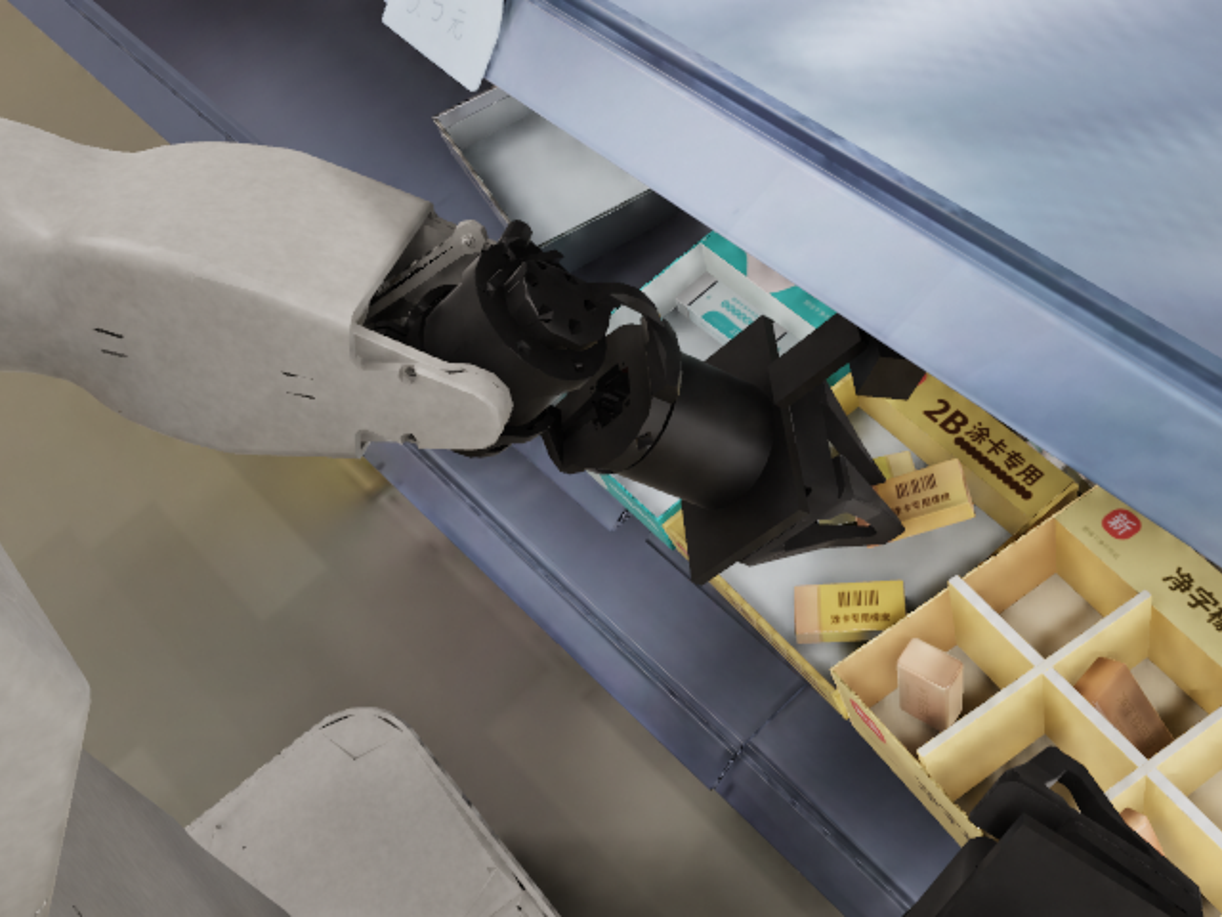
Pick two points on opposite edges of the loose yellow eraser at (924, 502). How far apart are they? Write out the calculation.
True size: about 2.9 cm
Edges: (915, 470), (933, 529)
Size in the image = sqrt((933 - 915)^2 + (529 - 470)^2) = 62 px
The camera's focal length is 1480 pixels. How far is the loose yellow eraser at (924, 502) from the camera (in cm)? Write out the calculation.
Depth = focal length * true size / size in the image = 1480 * 2.9 / 62 = 69.2 cm
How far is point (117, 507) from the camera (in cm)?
146.7
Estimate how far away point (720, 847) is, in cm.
117.3
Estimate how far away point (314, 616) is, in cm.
135.8
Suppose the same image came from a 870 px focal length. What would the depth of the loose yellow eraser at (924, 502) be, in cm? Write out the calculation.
Depth = focal length * true size / size in the image = 870 * 2.9 / 62 = 40.7 cm
